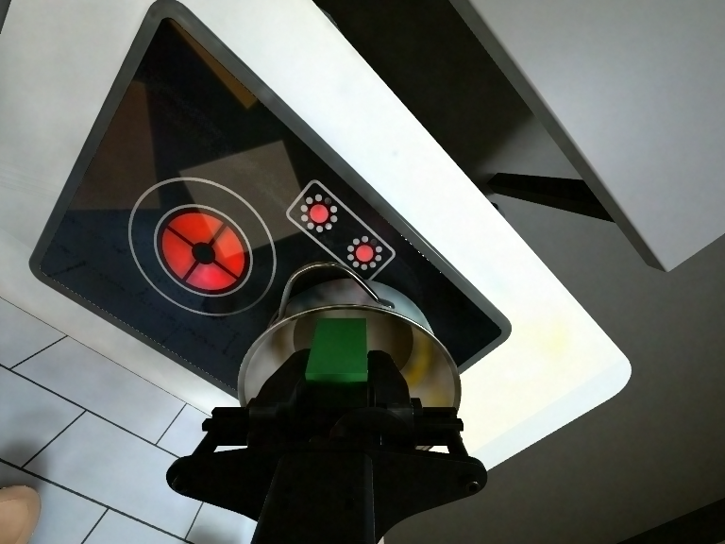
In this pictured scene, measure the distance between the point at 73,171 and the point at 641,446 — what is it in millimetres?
1677

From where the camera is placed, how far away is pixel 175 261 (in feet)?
0.573

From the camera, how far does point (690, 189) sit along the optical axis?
10.62 inches

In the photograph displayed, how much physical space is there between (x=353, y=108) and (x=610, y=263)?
3.063ft

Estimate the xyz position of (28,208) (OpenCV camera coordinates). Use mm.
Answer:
(-204, -39, 167)

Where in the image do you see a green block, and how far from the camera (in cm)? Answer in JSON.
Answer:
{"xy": [348, 383], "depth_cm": 11.6}

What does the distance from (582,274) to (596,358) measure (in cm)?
72.9

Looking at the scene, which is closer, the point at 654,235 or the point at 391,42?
the point at 654,235

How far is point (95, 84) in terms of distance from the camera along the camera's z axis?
142 mm

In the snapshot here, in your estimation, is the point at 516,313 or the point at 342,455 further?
the point at 516,313

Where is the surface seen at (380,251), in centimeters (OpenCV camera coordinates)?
(1.2, -1.3, 17.1)

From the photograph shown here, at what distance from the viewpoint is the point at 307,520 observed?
0.064 metres

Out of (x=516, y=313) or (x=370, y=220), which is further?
(x=516, y=313)

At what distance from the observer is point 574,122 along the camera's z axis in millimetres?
249

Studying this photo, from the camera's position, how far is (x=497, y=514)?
1211mm

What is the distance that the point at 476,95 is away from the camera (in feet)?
2.018

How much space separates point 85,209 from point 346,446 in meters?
0.200

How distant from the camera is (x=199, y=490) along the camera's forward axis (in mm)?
87
